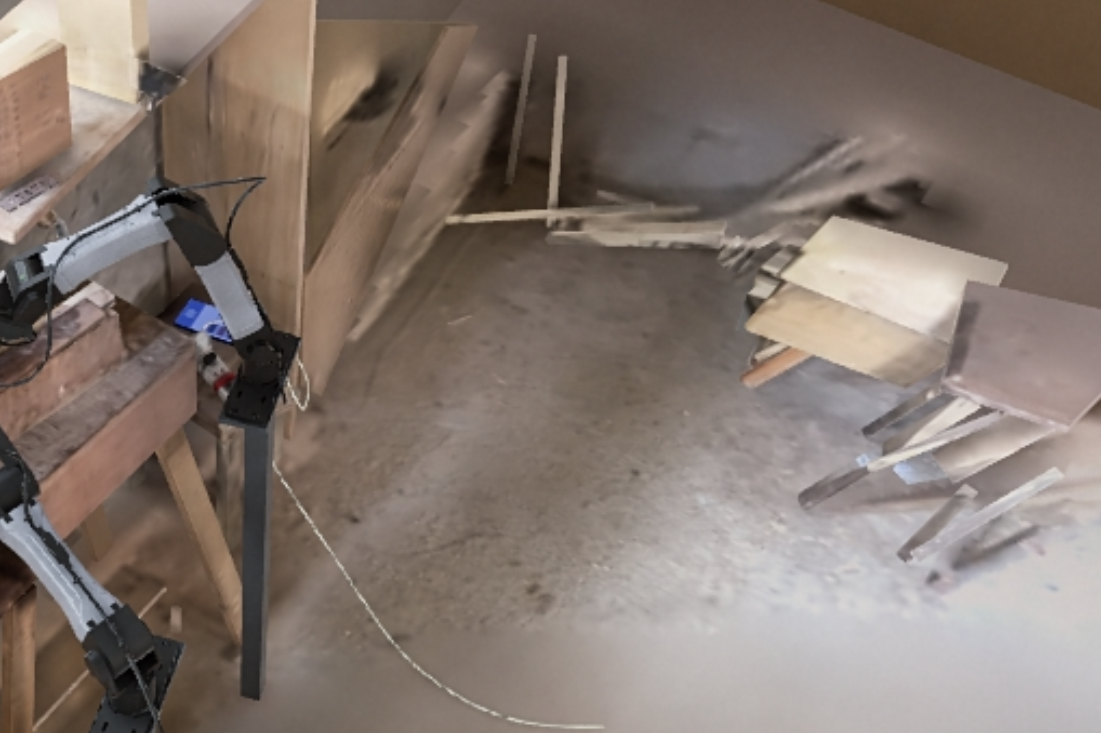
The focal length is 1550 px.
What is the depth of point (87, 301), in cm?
246.3
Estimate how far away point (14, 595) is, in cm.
249.5
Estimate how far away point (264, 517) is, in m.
2.800
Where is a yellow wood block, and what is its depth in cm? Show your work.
Location: (18, 81)
Edge pixels: (10, 37), (20, 179)
Span in the image = sqrt((20 - 10)^2 + (179 - 37)^2) = 142 px
Actual span: about 21.6 cm
Distance = focal length * actual span / span in the image = 1550 * 21.6 / 142 = 235.8 cm
